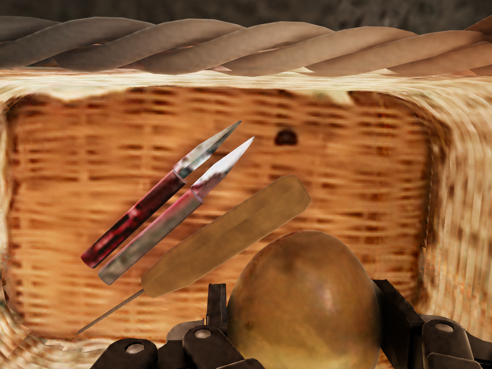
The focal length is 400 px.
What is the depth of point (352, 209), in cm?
21.4
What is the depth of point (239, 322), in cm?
14.2
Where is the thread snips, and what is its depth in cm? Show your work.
Position in the image: (172, 184)
Edge pixels: (86, 264), (231, 124)
Size in pixels = sqrt((231 - 86)^2 + (264 - 124)^2) = 202 px
Physical size ≈ 10.0 cm
Distance = focal length * physical size / size in pixels = 400 * 10.0 / 202 = 19.8 cm
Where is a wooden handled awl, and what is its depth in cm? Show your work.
Position in the image: (292, 194)
Edge pixels: (74, 335), (304, 186)
Size in pixels = sqrt((304 - 74)^2 + (335 - 186)^2) = 274 px
Physical size ≈ 14.0 cm
Distance = focal length * physical size / size in pixels = 400 * 14.0 / 274 = 20.4 cm
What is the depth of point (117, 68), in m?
0.098
